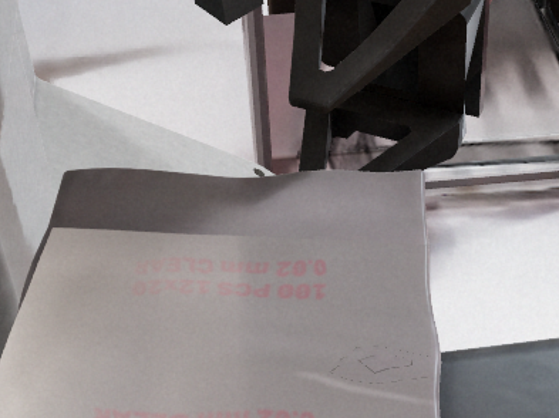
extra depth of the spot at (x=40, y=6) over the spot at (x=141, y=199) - 1.498 m.
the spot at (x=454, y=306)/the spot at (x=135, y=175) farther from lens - The spot at (x=454, y=306).
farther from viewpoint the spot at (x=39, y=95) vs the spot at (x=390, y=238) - The spot at (x=39, y=95).
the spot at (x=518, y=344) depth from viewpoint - 0.319 m.
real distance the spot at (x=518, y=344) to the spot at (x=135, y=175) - 0.143 m.
